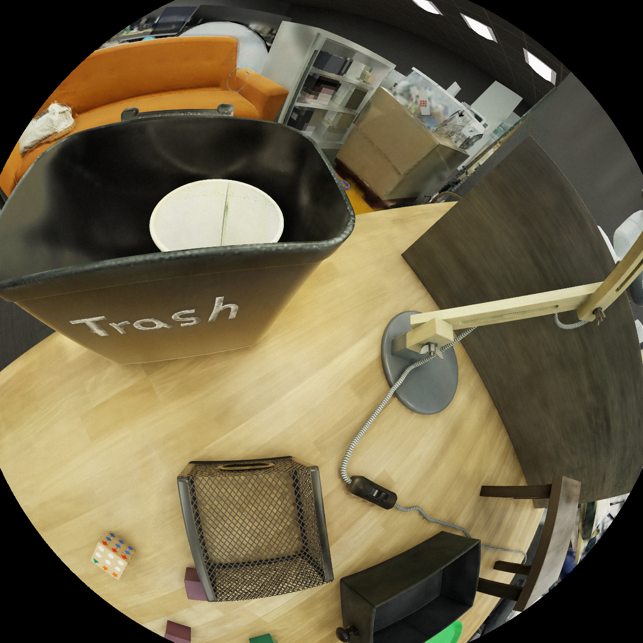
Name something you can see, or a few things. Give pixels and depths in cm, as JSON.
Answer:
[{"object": "desk lamp", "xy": [420, 394], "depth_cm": 28.0}, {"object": "black drawer", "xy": [374, 592], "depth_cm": 12.4}, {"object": "black lamp cable switch", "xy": [368, 491], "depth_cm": 19.8}, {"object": "small dark brown stool", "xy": [535, 491], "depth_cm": 18.2}, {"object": "dark mesh basket", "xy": [326, 571], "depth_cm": 11.6}]

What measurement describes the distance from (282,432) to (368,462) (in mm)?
102

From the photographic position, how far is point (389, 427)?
0.26 meters

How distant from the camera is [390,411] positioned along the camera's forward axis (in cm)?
26.4

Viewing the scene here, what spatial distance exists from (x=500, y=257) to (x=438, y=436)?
0.854 feet

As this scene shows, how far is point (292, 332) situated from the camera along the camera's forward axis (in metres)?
0.26

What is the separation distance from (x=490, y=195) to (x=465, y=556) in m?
0.48

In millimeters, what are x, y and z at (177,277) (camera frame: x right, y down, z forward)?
(-52, -16, 77)

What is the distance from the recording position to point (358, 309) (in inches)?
12.02

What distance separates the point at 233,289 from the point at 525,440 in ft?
1.77

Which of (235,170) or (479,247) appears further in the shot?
(479,247)

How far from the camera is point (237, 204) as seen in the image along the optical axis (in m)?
0.17

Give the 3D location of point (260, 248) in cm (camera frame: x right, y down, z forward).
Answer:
(-2.1, -2.5, 8.0)

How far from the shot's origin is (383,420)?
25.7 centimetres

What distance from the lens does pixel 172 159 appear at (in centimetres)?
12.2

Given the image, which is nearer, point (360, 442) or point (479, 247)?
point (360, 442)

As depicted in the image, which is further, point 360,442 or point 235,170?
point 360,442

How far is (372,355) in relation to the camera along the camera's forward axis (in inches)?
11.26
